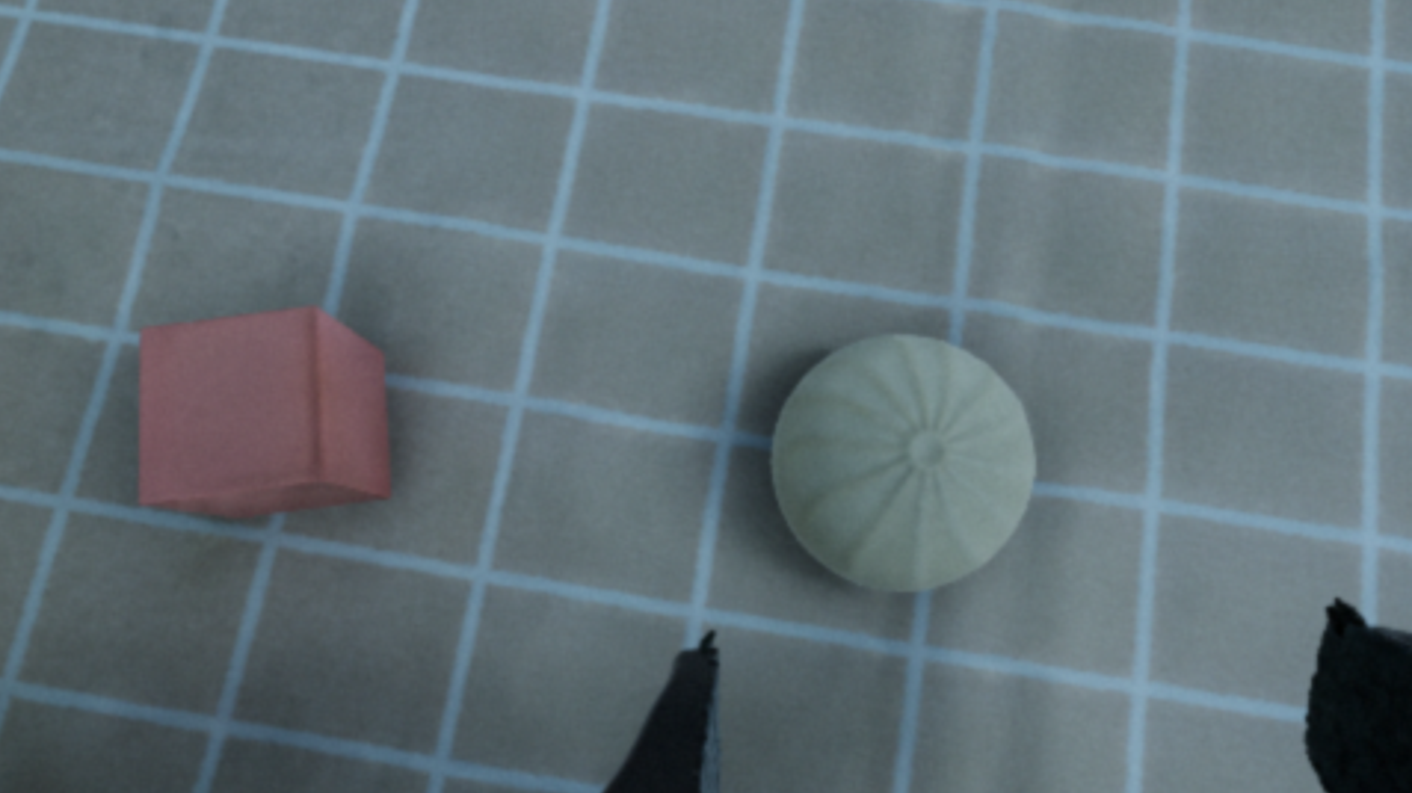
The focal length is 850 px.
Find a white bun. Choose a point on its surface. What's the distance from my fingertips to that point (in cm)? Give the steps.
Where the fingertips would meet: at (1019, 684), depth ≈ 11.5 cm
White bun: at (904, 430), depth ≈ 15.0 cm
Ahead = object depth − fingertip depth = 15.0 − 11.5 = 3.5 cm
Right of the fingertips ≈ -0.7 cm
Down from the fingertips ≈ -3.3 cm
Total distance = √(ahead² + right² + down²) = √(3.5² + (-0.7)² + (-3.3)²) = 4.9 cm
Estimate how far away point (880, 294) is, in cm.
19.6
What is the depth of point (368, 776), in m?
0.177
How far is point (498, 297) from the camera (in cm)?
19.7
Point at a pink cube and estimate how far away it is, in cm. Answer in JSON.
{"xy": [324, 436], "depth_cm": 15.8}
